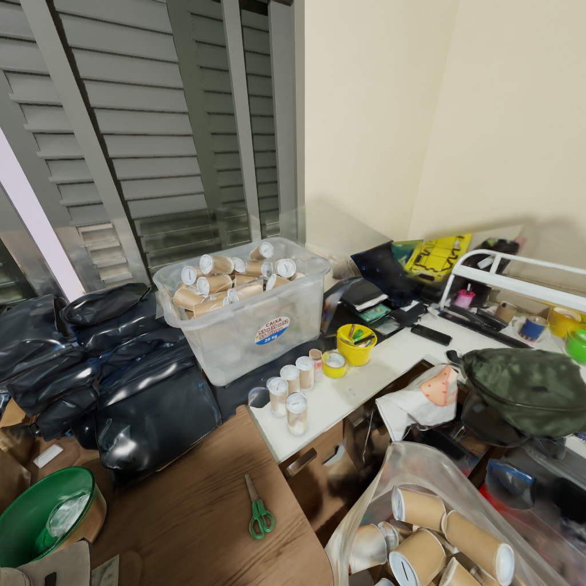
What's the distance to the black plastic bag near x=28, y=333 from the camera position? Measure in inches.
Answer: Approximately 22.4 inches.
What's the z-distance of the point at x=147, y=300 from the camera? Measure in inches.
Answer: Approximately 29.9 inches.
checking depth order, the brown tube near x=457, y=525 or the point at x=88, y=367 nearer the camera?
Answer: The brown tube near x=457, y=525.
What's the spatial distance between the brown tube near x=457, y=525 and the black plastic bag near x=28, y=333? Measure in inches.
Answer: Approximately 41.8 inches.
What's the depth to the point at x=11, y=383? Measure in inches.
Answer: Approximately 22.2 inches.
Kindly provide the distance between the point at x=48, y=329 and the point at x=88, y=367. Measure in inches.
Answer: Approximately 5.2 inches.
